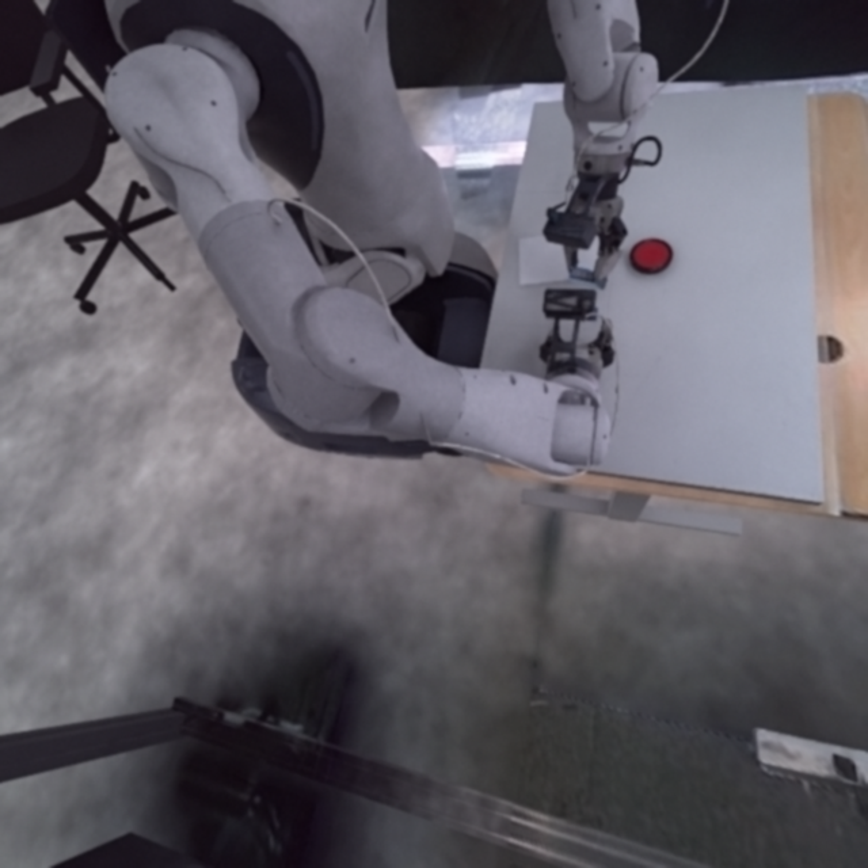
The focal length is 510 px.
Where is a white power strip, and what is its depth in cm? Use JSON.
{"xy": [814, 753], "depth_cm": 102.1}
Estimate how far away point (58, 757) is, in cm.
100.9
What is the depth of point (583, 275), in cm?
80.5
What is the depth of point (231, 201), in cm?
45.5
